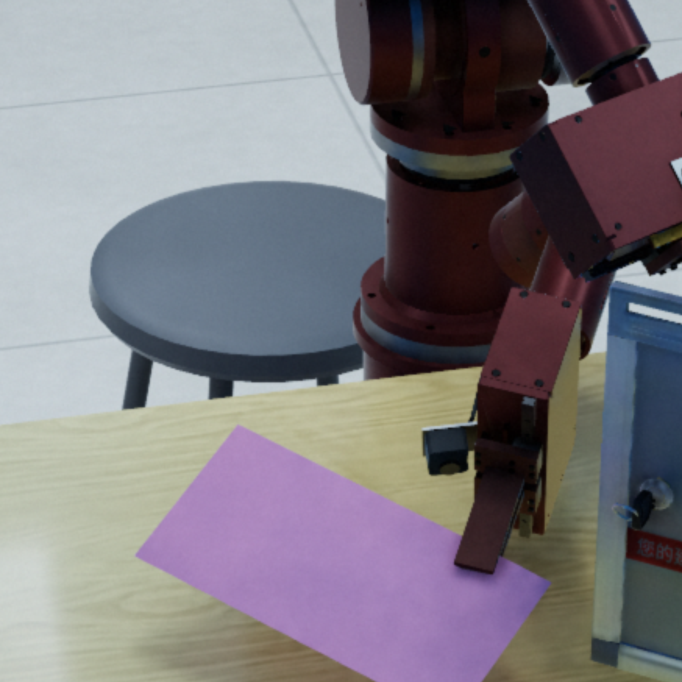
depth of the spot at <333, 192> relative to the spot at <170, 411>, how much more
0.86 metres
Along the viewing direction, how far away is the spot at <548, 419>?
1.90 metres
distance camera the spot at <373, 523>
1.93 metres
Guess how far the spot at <180, 564> is from the lens.
1.92 metres
From the viewpoint of this shot, is the spot at <507, 175> under 5 metres away? Write 1 for yes and 0 for no.
1
Could you check if the spot at <515, 219> is closer to the camera than 0.9 metres? Write 1 for yes and 0 for no.
0
Can you measure the spot at <548, 419> to the spot at <373, 523>?
0.12 metres
